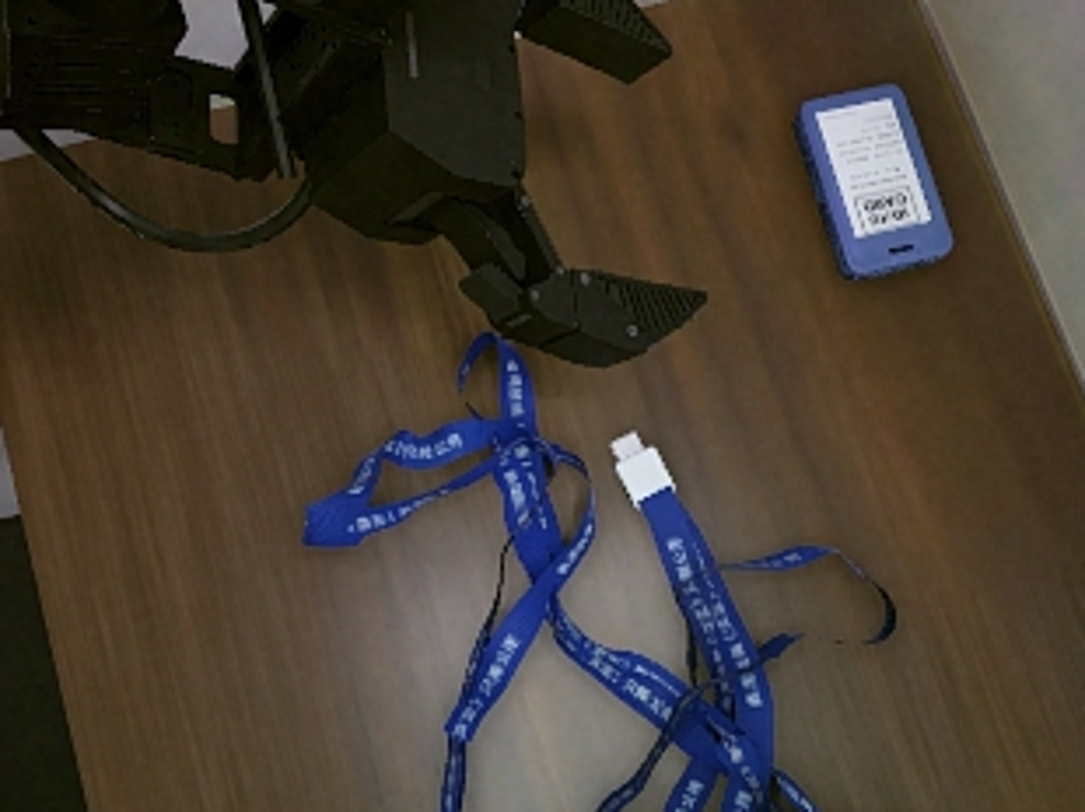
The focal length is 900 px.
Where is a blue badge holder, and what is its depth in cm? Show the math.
Pixel: (873, 152)
Edge pixels: (847, 95), (902, 262)
Apparent span = √((902 - 847)² + (262 - 95)²) = 176 px
Actual span ≈ 10.8 cm
Distance from the camera = focal length · actual span / apparent span = 900 · 10.8 / 176 = 55.2 cm
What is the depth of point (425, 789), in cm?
47.0
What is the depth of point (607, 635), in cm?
49.2
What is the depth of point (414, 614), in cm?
48.6
